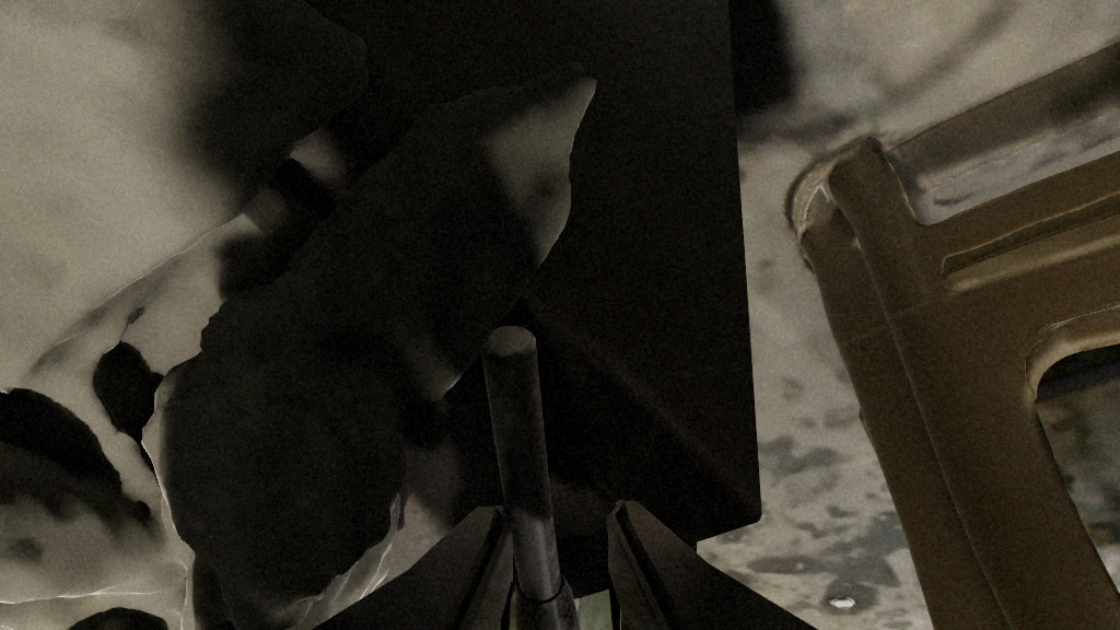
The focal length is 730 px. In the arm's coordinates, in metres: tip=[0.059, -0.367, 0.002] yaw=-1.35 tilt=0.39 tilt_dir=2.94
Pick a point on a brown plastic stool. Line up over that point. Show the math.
Brown plastic stool: pixel (887, 281)
Going straight down, the gripper lands at: (572, 498)
Offset right in the picture ≈ 0.117 m
Offset up in the picture ≈ -0.096 m, after correcting for the viewing angle (in raw pixels, the point is above the landing spot)
Picture right, in the arm's axes = (cos(yaw), sin(yaw)) = (cos(-1.35), sin(-1.35)) = (0.219, -0.976)
Picture up, in the arm's axes = (-sin(yaw), cos(yaw)) = (0.976, 0.219)
Move = offset right · picture right + offset up · picture up = 0.117 · (0.219, -0.976) + (-0.096) · (0.976, 0.219) = (-0.068, -0.135) m
Target = tip + move = (0.059, -0.367) + (-0.068, -0.135) = (-0.009, -0.502) m
Distance to move = √((-0.068)² + (-0.135)²) = 0.151 m
Lined up already (within 0.02 m)? 0.151 ≥ 0.02, so no
